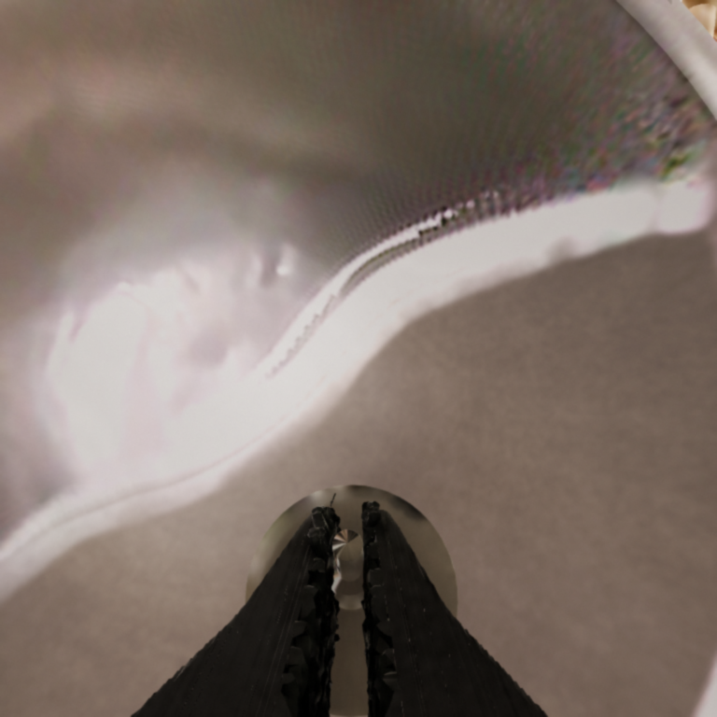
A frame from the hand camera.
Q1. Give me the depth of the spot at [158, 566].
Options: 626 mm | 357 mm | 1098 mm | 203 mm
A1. 203 mm

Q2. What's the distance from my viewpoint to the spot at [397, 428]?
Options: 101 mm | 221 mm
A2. 221 mm

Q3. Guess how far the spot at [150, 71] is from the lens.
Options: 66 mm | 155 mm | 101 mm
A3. 155 mm

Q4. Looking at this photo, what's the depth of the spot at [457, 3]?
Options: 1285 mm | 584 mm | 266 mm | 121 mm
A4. 121 mm

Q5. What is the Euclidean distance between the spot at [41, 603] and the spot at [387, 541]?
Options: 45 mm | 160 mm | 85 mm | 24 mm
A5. 160 mm

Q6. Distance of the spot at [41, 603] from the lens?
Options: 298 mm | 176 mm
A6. 176 mm

